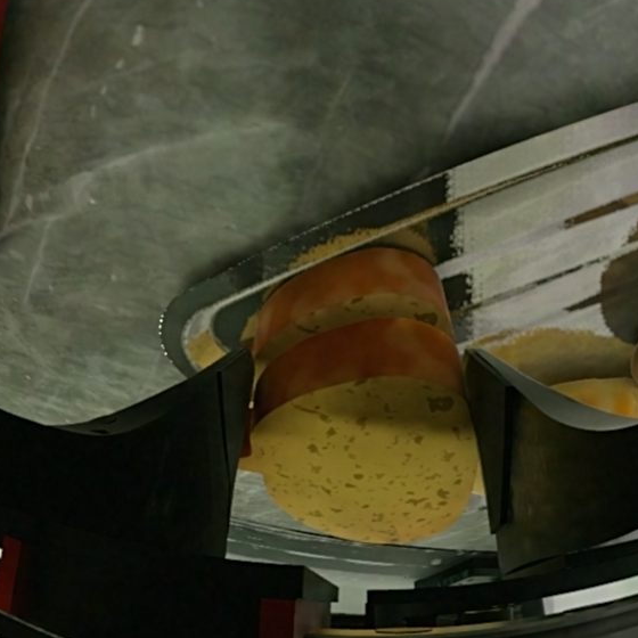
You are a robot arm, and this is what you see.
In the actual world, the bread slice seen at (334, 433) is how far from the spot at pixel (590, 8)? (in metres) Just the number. 0.158
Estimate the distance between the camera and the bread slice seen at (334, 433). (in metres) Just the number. 0.138
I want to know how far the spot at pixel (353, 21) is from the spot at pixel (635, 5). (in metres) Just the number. 0.090
